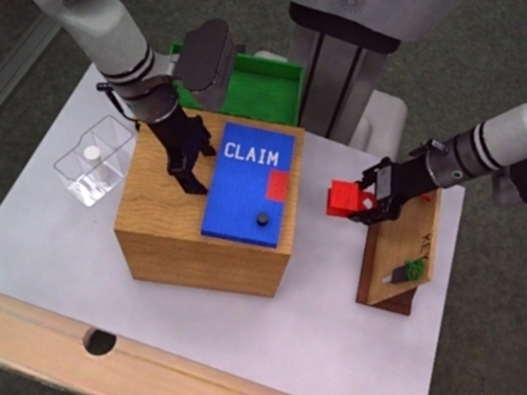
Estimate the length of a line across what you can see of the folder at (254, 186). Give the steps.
Physical span ≈ 10.4 cm
Edge pixels: (212, 178), (286, 193)
Span in pixels = √((286 - 212)² + (193 - 178)²) = 76 px
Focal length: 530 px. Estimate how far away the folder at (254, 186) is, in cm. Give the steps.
Depth = focal length · physical span / span in pixels = 530 · 10.4 / 76 = 72.5 cm
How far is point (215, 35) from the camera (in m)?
0.56
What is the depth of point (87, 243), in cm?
91.5
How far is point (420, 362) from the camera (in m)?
0.93
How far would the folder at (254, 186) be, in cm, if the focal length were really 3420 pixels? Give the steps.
Depth = focal length · physical span / span in pixels = 3420 · 10.4 / 76 = 468.0 cm
